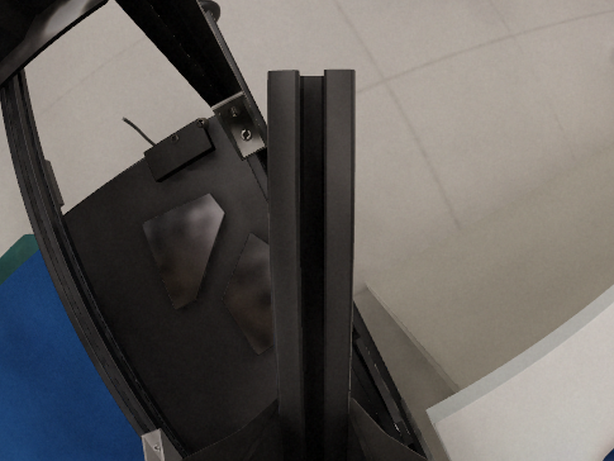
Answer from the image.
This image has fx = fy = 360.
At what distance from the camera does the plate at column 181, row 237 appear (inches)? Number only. 9.1
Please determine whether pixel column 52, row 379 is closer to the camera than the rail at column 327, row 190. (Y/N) N.
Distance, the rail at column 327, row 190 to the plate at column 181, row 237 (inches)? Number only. 6.9
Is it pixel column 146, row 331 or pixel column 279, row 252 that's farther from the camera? pixel column 146, row 331
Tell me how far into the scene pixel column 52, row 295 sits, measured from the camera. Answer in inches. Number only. 9.0
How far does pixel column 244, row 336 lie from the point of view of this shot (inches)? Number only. 9.1
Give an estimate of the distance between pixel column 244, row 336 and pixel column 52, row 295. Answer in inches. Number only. 6.2
